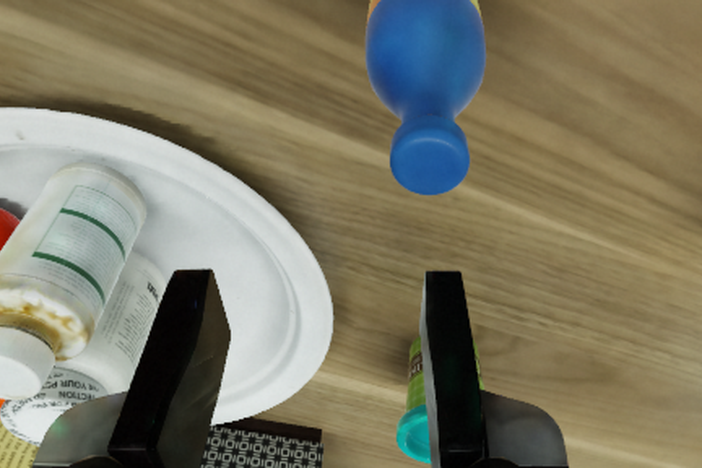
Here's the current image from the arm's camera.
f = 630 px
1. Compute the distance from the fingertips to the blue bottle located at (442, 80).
That's about 0.058 metres.
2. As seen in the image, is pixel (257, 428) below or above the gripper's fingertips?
Pixel (257, 428) appears below the gripper's fingertips in the image.
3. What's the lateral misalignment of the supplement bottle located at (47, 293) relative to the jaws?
Should be 0.104 metres to the left.
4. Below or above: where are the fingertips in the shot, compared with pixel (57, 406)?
In the shot, the fingertips are above pixel (57, 406).
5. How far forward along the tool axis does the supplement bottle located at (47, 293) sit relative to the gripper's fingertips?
About 0.060 metres.
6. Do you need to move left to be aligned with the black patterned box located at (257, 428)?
Yep
